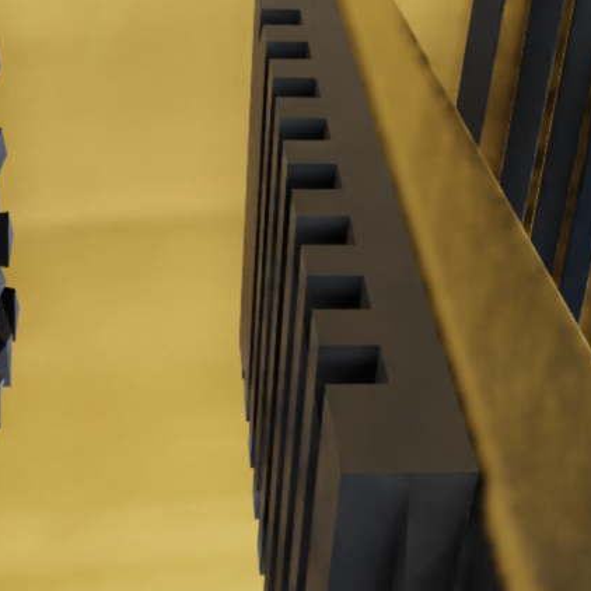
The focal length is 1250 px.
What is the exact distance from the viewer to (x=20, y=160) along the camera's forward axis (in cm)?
11.4

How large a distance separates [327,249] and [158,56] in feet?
0.23

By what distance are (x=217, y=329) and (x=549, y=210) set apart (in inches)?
1.37

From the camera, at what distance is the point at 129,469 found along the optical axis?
0.448ft

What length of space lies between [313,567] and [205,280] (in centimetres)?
8.3

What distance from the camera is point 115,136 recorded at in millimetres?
114

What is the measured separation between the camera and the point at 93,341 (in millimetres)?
127

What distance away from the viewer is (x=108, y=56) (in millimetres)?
110

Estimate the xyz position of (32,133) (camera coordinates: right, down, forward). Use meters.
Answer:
(-0.024, -0.015, 0.113)

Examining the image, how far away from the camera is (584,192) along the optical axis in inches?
4.60

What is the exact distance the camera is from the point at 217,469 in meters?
0.14

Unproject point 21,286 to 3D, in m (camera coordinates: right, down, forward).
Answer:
(-0.027, -0.001, 0.122)

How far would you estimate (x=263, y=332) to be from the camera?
6.1 cm

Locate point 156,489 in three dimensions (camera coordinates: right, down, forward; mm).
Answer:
(-16, 22, 139)

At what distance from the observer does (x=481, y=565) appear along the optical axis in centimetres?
3.5
